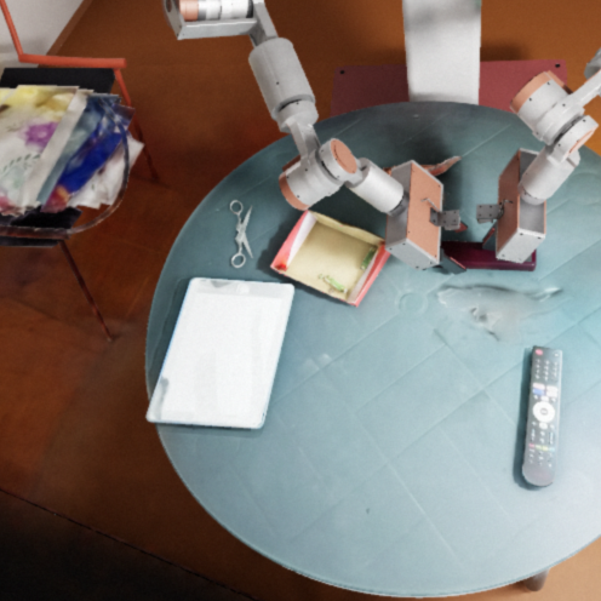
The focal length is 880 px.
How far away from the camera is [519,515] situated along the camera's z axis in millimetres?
1285

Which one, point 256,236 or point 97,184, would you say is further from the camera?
point 97,184

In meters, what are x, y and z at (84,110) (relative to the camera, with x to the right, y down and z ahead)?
(-0.534, -0.468, 2.167)

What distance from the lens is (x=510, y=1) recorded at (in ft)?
8.79

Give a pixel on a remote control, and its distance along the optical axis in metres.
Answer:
(547, 430), 1.314 metres

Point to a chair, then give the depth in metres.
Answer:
[97,75], 2.366 metres

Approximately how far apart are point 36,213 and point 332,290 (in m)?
0.94

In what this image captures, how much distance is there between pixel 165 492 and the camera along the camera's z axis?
2.12 meters

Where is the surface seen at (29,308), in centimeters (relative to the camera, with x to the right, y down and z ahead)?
(-74.3, 2.1, 242.7)

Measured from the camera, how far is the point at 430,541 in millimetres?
1288

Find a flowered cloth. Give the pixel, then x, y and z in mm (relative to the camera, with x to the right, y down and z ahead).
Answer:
(38, 110), at (-627, -454, 2101)

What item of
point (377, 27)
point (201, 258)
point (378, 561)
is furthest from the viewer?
point (377, 27)

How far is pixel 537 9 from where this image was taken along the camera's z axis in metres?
2.65

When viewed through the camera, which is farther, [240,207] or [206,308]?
[240,207]

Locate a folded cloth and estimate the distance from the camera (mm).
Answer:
(89, 127), 2139 mm

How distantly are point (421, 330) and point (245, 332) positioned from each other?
291 mm

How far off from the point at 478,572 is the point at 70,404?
52.01 inches

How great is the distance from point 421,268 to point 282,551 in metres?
0.48

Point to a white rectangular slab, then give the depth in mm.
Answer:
[225, 356], 1457 mm

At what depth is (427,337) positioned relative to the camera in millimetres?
1437

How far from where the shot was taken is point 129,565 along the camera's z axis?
2.05m

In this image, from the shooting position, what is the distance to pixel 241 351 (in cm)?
145.7
